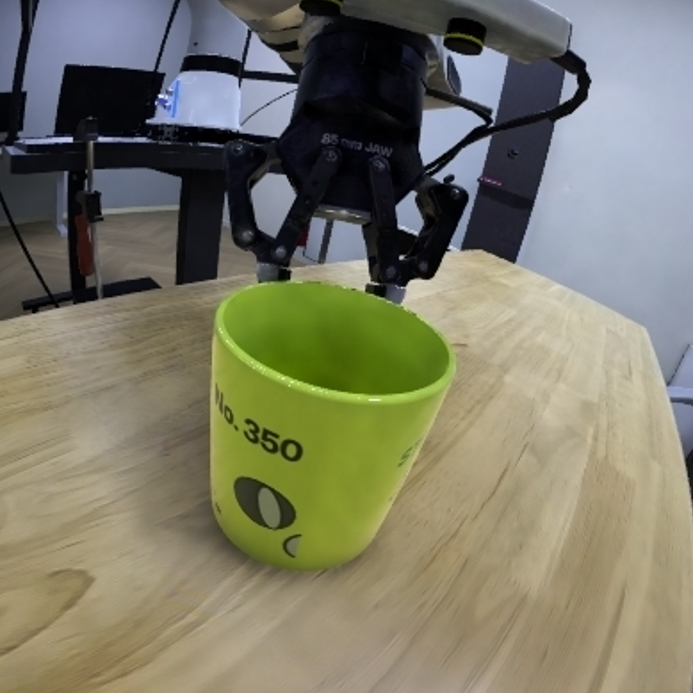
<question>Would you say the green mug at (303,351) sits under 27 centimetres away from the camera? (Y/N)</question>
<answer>Y</answer>
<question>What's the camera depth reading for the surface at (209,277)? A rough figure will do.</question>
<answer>about 69 centimetres</answer>
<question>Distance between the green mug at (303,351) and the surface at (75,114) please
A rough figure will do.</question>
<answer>about 125 centimetres</answer>
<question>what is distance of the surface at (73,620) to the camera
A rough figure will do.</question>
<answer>about 9 centimetres</answer>
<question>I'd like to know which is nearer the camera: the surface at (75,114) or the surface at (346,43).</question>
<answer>the surface at (346,43)</answer>
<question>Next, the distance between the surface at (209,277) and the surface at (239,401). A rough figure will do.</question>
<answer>about 65 centimetres</answer>
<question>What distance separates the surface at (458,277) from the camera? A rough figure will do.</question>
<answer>about 65 centimetres</answer>
